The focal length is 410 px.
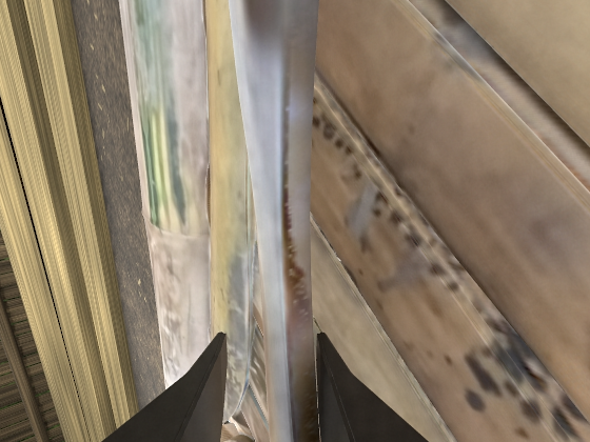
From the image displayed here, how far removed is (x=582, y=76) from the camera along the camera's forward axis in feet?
0.324

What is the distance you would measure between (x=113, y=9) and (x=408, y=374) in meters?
0.770

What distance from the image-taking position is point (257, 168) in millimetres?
102

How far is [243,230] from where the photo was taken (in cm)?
21.4

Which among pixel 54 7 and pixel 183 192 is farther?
pixel 54 7

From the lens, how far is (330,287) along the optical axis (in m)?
0.185

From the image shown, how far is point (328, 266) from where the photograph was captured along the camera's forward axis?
0.184 meters

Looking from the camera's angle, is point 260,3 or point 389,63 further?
point 389,63

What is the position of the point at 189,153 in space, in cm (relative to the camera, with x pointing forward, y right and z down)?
(23.8, -6.1, -3.8)

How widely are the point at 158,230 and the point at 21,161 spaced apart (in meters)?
0.967

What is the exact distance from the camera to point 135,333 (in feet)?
3.895

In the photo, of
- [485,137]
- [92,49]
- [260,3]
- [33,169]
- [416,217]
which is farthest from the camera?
[33,169]

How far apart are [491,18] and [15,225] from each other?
124.2 centimetres

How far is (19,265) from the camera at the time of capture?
1.110 metres

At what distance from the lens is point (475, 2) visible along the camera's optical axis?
0.373 feet

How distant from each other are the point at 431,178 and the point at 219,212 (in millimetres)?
125

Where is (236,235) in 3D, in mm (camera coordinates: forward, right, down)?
(218, -31, 8)
